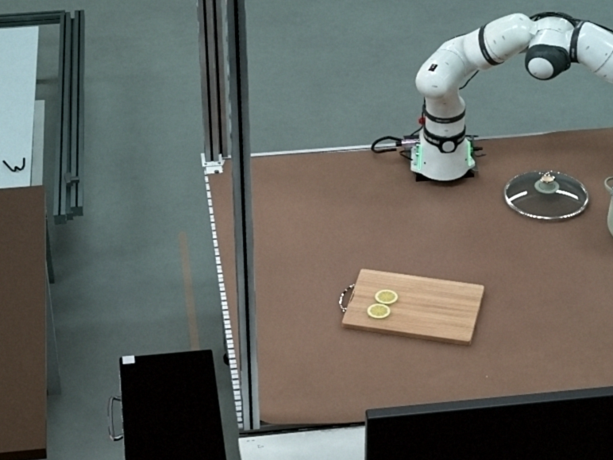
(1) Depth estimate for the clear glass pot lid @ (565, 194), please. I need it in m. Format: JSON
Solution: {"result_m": 4.81}
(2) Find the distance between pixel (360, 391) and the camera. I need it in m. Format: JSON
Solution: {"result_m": 4.18}
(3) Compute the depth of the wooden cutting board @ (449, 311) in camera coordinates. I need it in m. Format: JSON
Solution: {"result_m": 4.40}
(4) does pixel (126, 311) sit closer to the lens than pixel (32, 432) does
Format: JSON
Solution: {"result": false}
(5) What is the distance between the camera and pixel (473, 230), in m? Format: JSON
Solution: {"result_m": 4.73}
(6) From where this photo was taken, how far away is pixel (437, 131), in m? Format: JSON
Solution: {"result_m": 4.80}
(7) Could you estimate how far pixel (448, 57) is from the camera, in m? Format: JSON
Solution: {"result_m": 4.68}
